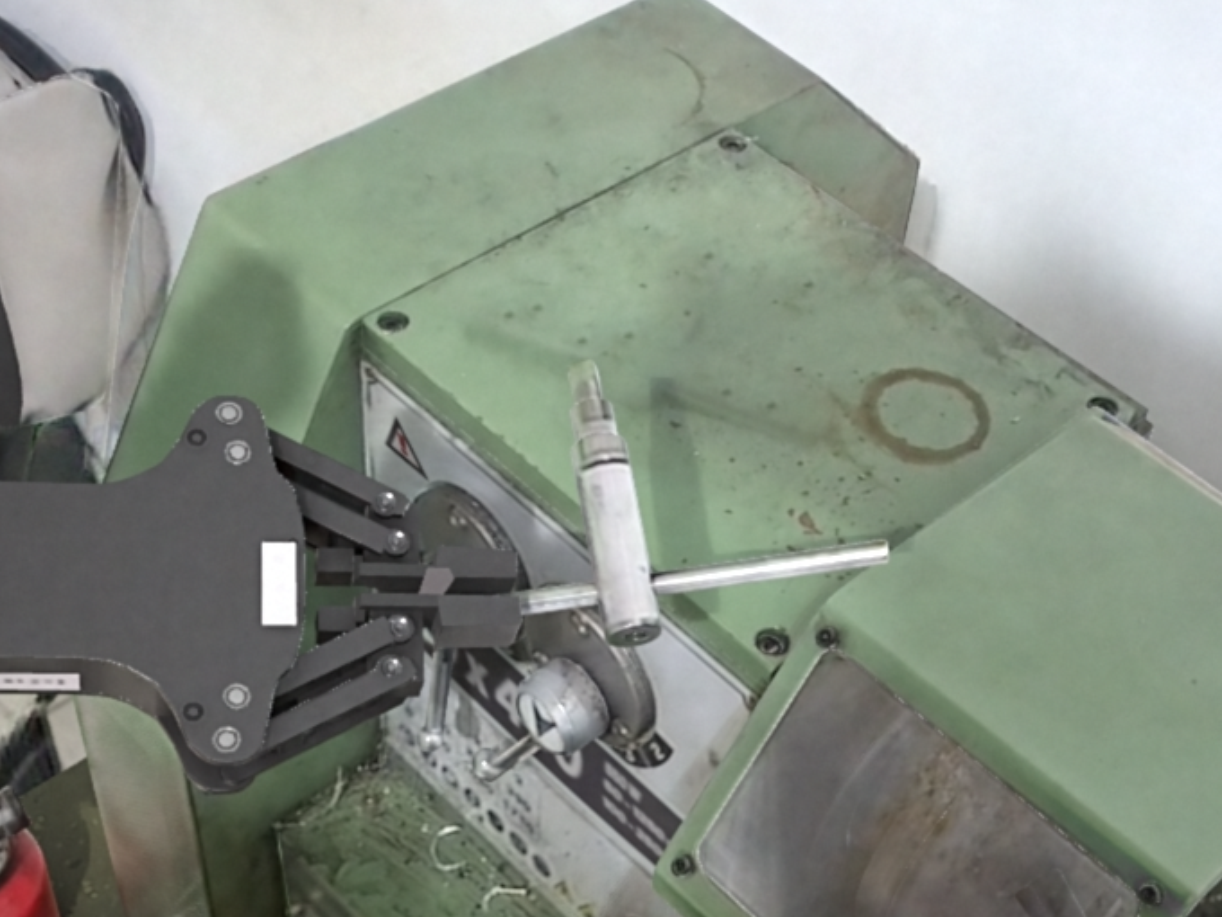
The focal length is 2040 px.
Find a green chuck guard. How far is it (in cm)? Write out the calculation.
Pixel: (1129, 614)
Edges: (844, 585), (1194, 906)
Apparent span = √((1194 − 844)² + (906 − 585)²) = 475 px
Physical span ≈ 12.9 cm
Depth = focal length × physical span ÷ apparent span = 2040 × 12.9 ÷ 475 = 55.4 cm
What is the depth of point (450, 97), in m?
0.74
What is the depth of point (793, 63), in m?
0.78
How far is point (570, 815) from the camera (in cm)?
73.4
